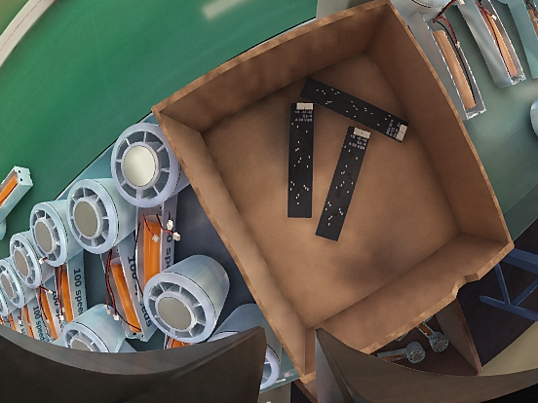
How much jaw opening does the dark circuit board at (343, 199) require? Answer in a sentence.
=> The dark circuit board at (343, 199) is approximately 2.0 cm in width.
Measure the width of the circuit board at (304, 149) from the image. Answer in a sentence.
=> The circuit board at (304, 149) is roughly 1.9 cm across.
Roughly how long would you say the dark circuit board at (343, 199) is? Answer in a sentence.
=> The longest side of the dark circuit board at (343, 199) is approximately 9.3 cm.
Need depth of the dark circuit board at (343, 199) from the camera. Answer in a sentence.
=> From the lens, the dark circuit board at (343, 199) is about 22.1 cm away.
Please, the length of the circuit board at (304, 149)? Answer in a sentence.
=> Measured end to end, the circuit board at (304, 149) is approximately 9.3 cm.
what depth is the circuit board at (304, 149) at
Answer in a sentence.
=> Measured from the camera, the circuit board at (304, 149) is 21.9 cm away.
